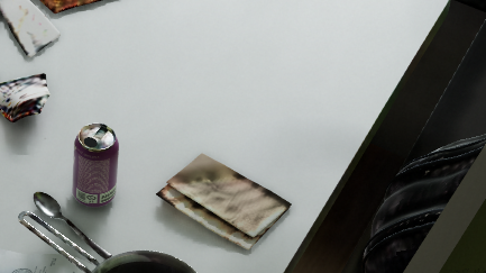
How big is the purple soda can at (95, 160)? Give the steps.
Actual size ≈ 12.8 cm
Edges: (93, 206), (97, 122)
Size in pixels = √((97 - 93)² + (206 - 122)²) = 84 px
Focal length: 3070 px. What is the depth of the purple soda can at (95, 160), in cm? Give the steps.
Distance from the camera = focal length · actual size / size in pixels = 3070 · 12.8 / 84 = 467.8 cm
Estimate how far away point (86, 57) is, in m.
4.761
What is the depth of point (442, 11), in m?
4.855
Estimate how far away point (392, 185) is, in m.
4.702
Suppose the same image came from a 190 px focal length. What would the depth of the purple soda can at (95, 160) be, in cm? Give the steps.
Distance from the camera = focal length · actual size / size in pixels = 190 · 12.8 / 84 = 29.0 cm
